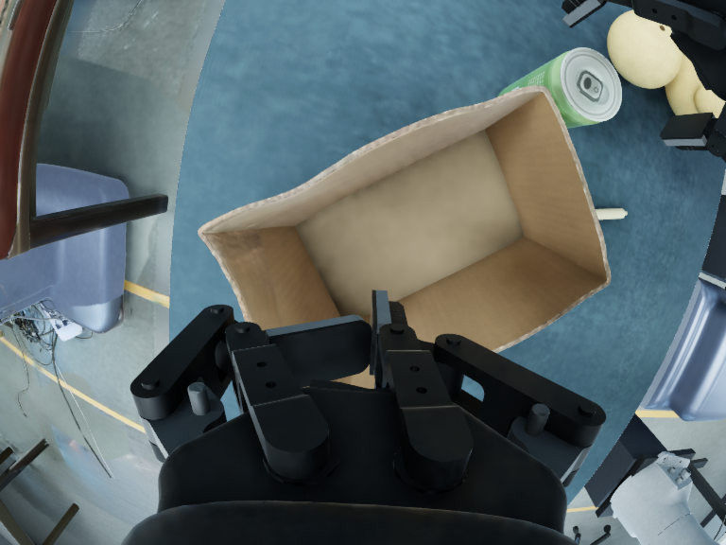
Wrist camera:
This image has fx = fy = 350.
<question>Tell me how much farther the gripper must advance to line up with the point at (637,56).</question>
<answer>15.1 cm.</answer>
<question>Tell me how much farther the gripper must advance to line up with the point at (188,186).</question>
<answer>21.1 cm.</answer>
<question>Tell me how much farther the gripper must advance to line up with the point at (620,41).</question>
<answer>16.4 cm.</answer>
<question>how about the point at (188,186), up or down from the gripper's centerline in the gripper cam?</question>
<answer>Up.</answer>
<question>I'm aiming for the point at (637,56): left or right from here?</question>
<answer>Right.</answer>
<question>How much left-right adjustment before the fingers are lined up with the point at (620,41)?</question>
<answer>25.2 cm to the right.</answer>
<question>What's the horizontal offset of the point at (188,186) from the tool tip in this view?</question>
<answer>21.0 cm to the left.</answer>
